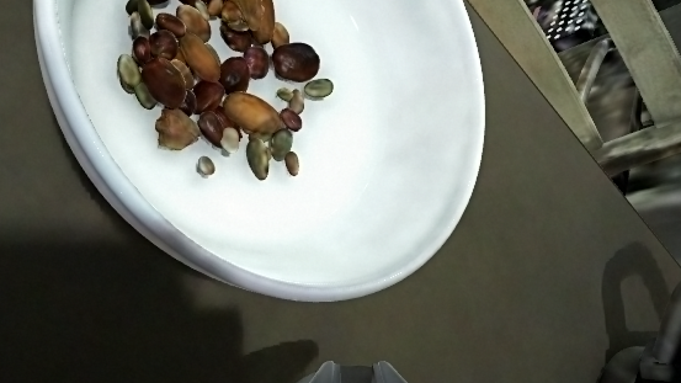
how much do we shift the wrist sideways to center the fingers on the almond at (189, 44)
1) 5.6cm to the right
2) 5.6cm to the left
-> 2
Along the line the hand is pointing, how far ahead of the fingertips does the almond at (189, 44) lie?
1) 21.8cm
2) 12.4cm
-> 2
